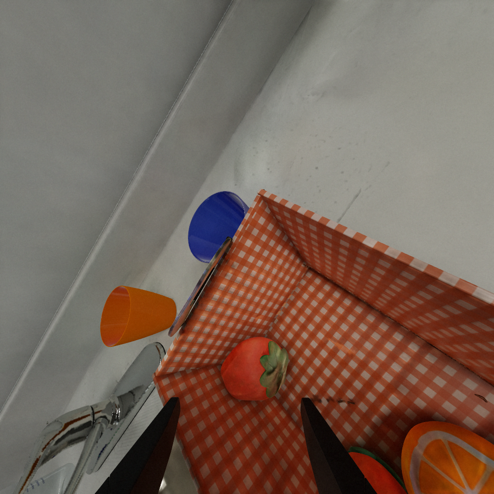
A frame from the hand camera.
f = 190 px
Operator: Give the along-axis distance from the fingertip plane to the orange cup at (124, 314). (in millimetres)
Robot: 177
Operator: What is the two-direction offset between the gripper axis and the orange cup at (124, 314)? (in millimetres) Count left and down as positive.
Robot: [186, 68]
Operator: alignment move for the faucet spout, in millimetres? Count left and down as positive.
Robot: [179, 183]
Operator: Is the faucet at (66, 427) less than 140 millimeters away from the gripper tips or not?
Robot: No
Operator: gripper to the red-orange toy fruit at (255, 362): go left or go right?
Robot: right
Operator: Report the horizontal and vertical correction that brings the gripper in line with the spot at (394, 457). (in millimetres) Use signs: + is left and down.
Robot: [-109, 71]
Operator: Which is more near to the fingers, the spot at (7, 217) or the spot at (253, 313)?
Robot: spot at (253, 313)
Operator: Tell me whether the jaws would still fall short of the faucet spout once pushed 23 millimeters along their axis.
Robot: Yes
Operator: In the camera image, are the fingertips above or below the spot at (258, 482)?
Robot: Above
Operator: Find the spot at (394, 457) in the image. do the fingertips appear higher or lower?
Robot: Higher
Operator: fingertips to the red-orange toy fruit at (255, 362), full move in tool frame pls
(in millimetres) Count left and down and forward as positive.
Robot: [-11, 23, 49]
